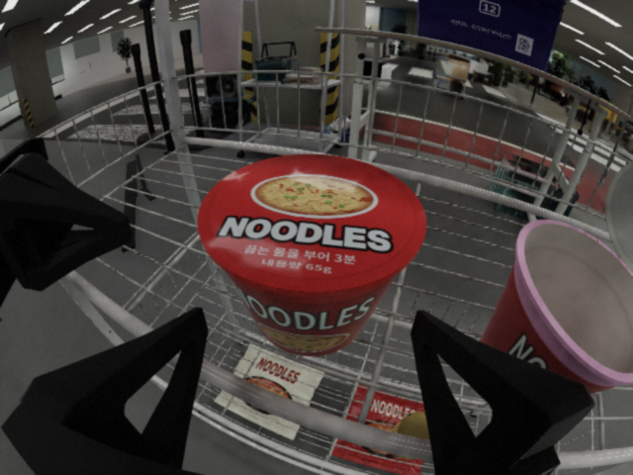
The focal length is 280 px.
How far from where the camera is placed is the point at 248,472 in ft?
1.581

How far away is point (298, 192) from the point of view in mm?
117

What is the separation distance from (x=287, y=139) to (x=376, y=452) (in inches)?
65.13

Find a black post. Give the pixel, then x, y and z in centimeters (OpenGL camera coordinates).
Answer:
(185, 35), at (-83.7, 129.2, -135.1)

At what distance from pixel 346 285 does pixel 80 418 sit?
0.255ft

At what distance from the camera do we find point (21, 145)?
9.9 centimetres

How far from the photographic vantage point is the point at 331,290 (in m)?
0.080

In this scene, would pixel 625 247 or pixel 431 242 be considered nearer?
pixel 625 247

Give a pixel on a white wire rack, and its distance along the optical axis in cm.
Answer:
[295,408], 11.0 cm

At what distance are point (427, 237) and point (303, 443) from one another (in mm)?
903

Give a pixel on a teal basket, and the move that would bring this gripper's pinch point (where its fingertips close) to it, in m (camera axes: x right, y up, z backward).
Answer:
(294, 64), offset (-0.131, 1.075, -1.374)

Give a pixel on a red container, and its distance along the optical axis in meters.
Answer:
(344, 226), 0.101 meters

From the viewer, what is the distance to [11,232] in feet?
0.273

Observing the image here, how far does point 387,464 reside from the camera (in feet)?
1.442

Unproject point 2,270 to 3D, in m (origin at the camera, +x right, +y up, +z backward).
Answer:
(-0.183, -0.019, -0.090)

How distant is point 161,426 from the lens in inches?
2.98

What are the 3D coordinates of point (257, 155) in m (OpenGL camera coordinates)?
(-0.366, 0.507, -1.687)

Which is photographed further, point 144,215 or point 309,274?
point 144,215

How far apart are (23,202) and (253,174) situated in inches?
4.52

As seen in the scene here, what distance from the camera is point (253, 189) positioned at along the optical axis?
0.119 metres
